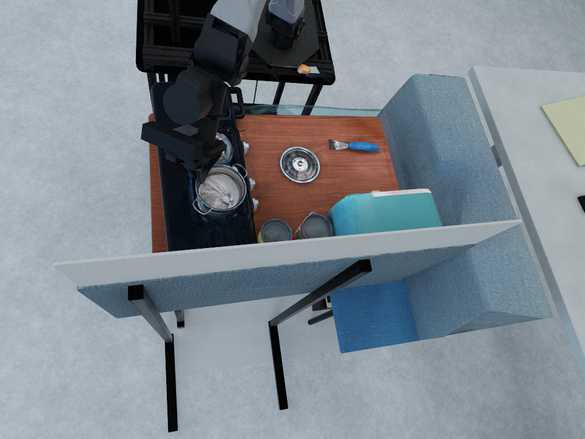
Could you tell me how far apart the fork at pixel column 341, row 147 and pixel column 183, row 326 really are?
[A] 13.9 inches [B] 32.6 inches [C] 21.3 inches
B

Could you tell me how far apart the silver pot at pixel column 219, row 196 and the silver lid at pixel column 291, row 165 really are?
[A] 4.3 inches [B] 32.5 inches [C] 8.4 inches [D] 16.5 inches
C

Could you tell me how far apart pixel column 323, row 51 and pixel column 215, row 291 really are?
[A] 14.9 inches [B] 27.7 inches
B

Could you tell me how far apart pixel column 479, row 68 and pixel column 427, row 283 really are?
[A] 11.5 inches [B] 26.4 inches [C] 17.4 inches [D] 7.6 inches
B

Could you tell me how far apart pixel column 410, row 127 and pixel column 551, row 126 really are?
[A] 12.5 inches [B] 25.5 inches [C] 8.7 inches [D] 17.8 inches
D

